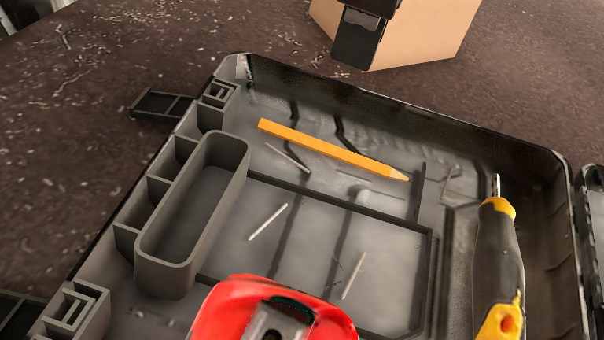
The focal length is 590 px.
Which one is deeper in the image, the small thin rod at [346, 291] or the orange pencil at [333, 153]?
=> the orange pencil
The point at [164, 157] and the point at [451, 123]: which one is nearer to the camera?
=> the point at [164, 157]
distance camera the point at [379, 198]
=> 13.9 inches
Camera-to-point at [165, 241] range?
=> 11.8 inches
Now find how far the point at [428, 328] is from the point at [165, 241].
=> 5.5 inches
